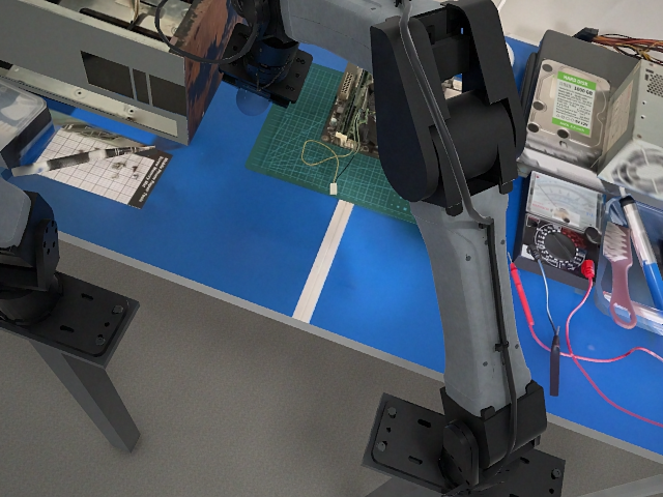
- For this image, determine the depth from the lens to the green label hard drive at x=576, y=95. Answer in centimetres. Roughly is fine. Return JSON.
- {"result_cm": 85}
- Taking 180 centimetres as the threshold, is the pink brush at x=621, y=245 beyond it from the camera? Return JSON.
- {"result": false}
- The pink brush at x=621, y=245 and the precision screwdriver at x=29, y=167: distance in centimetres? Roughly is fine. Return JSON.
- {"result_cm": 74}
